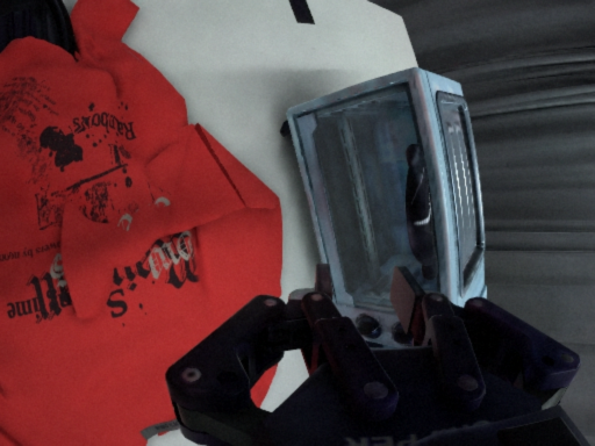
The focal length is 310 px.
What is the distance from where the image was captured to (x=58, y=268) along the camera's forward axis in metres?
0.203

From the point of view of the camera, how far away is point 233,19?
33.4 centimetres

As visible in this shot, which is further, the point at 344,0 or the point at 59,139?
the point at 344,0

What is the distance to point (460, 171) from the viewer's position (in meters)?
0.338

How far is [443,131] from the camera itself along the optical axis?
0.862 ft

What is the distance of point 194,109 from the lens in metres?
0.304

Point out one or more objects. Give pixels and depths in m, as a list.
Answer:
- grey metal tray [466, 206]: 0.357 m

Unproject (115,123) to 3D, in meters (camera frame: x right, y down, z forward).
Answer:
(-0.159, -0.087, 0.226)

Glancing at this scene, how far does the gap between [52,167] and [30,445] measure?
0.800 ft

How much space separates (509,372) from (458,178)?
0.924 ft

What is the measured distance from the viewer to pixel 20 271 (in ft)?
0.578

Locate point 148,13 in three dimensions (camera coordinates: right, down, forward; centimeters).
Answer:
(-16.3, -22.9, 25.3)

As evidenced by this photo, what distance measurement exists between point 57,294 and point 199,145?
0.193 meters

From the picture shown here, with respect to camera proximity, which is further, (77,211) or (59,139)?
(77,211)

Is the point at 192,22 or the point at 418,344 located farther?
the point at 192,22

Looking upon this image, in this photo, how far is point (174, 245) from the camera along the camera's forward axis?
27.7cm

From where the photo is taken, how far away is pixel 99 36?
0.206m

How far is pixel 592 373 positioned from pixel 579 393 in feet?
0.352
